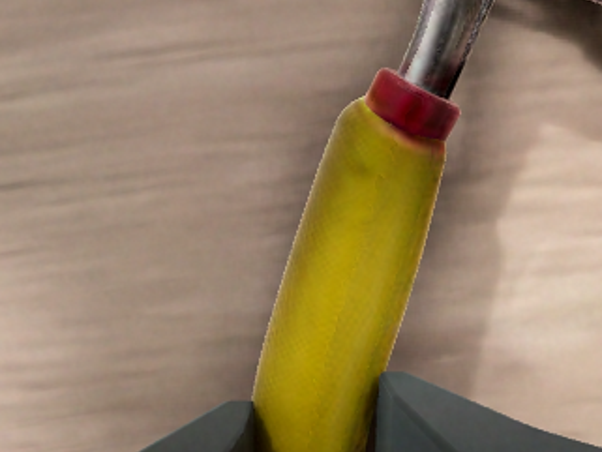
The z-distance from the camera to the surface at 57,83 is one hundred seventeen millimetres.
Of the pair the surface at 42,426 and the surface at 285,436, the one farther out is the surface at 42,426.
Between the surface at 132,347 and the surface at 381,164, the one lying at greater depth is the surface at 132,347.
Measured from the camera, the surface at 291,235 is one hundred sixteen millimetres away.
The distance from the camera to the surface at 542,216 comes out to one hundred twelve millimetres.
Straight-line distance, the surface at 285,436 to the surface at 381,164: twenty-five millimetres.
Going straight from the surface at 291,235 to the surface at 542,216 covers twenty-five millimetres.
